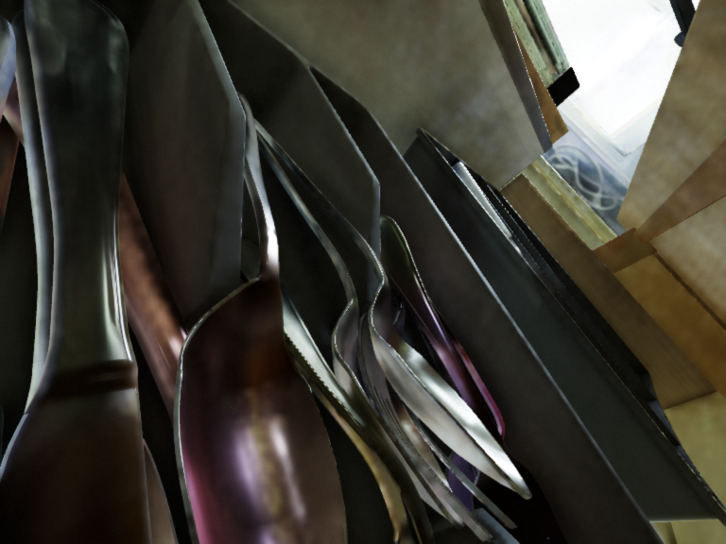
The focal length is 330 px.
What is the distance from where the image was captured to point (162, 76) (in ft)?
0.373

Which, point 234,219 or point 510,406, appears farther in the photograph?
point 510,406

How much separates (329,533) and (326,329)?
6.9cm

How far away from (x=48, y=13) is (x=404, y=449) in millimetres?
151

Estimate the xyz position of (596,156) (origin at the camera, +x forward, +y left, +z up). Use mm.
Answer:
(1014, -722, 359)

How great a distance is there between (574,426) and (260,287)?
0.432ft

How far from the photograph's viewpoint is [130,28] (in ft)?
0.440

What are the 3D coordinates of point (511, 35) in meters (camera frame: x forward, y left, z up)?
(0.293, -0.133, 0.212)

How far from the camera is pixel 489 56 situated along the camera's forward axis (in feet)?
0.991

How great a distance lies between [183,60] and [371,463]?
13.4 centimetres

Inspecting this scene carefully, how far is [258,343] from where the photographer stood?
88 millimetres

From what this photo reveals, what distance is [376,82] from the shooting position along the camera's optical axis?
265 mm

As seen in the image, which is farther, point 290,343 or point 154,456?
point 290,343

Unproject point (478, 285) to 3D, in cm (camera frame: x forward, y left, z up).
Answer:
(15.9, -5.6, -0.7)

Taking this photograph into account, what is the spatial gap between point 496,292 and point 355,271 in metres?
0.173

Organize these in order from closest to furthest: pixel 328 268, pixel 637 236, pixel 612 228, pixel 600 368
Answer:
pixel 328 268 < pixel 600 368 < pixel 637 236 < pixel 612 228

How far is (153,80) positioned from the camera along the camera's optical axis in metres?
0.118

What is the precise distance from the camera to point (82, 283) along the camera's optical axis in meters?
0.060

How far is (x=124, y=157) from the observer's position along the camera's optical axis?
0.110 meters

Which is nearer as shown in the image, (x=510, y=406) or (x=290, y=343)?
(x=290, y=343)

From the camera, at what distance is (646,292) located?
1.748 feet

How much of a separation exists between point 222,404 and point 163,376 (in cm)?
1.4

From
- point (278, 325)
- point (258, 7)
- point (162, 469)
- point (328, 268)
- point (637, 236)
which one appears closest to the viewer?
point (162, 469)
